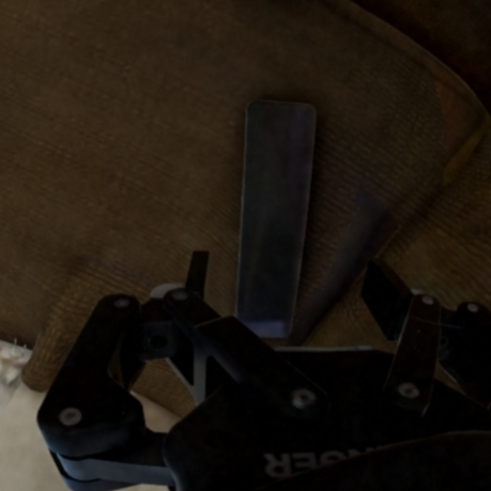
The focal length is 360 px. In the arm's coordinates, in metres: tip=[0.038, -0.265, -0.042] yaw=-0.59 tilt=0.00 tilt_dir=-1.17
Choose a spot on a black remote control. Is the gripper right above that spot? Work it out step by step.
Black remote control: pixel (269, 150)
Spot straight below the gripper: (276, 235)
Gap right in the picture ≈ -0.008 m
Gap up in the picture ≈ 0.049 m
Picture right, in the arm's axes = (cos(yaw), sin(yaw)) = (cos(-0.59), sin(-0.59)) = (0.831, -0.556)
Picture up, in the arm's axes = (-sin(yaw), cos(yaw)) = (0.556, 0.831)
Move = gap right × picture right + gap up × picture up = -0.008 × (0.831, -0.556) + 0.049 × (0.556, 0.831) = (0.021, 0.045) m
Goal = tip + move = (0.038, -0.265) + (0.021, 0.045) = (0.059, -0.220) m
Distance to move = √(0.021² + 0.045²) = 0.050 m
Lined up (within 0.02 m)? 0.050 ≥ 0.02, so no
